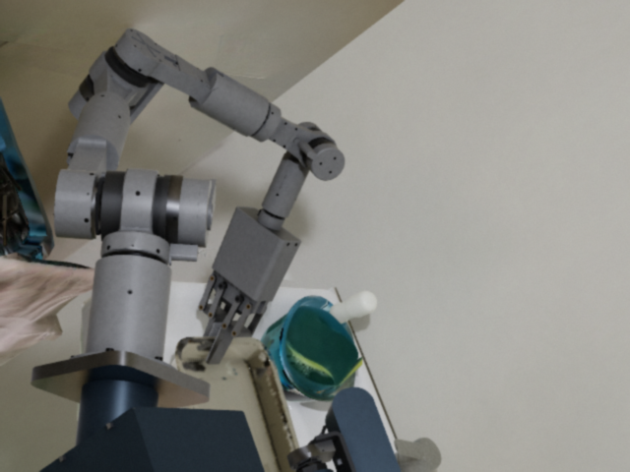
If you measured straight from the white cylinder at (341,310) to the spot at pixel (345,305) with a ruler, what would you get? 0.01m
please estimate depth for the spot at pixel (251,239) 2.63m
quick q: the white cylinder at (341,310) under 5m from the cam? (yes/no) yes
Estimate the distance between the camera and the spot at pixel (345,305). 2.83m
Who's closer to the camera, the spot at pixel (336,371) or the spot at pixel (118,214)? the spot at pixel (118,214)
Is it the case that the spot at pixel (213,108) lies farther from the camera than the spot at pixel (97,349)? (yes/no) yes
